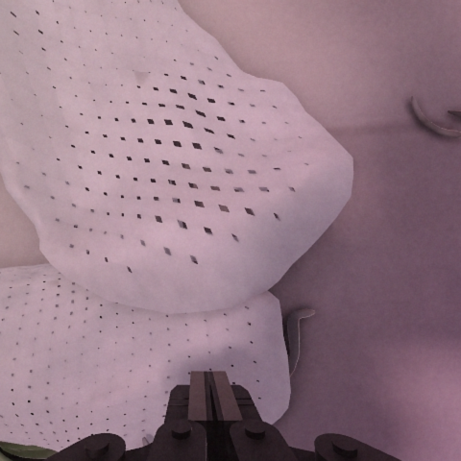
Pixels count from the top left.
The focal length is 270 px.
- What do the fingertips have to move, sideways, up/down and forward/back, to reach the point at (156,341) in cm? Tell me briefly.
- That's 3.1 cm left, 0.0 cm up and 8.5 cm forward.
- Sideways, where's the thin grey strand at (295,334) compared to the fingertips in cm? Tell me briefly.
- From here, 7.3 cm right.
- Forward gap along the tool axis between gripper tips and the thin grey strand at (295,334) in cm? Tell me briefly.
- About 10.9 cm along the axis.
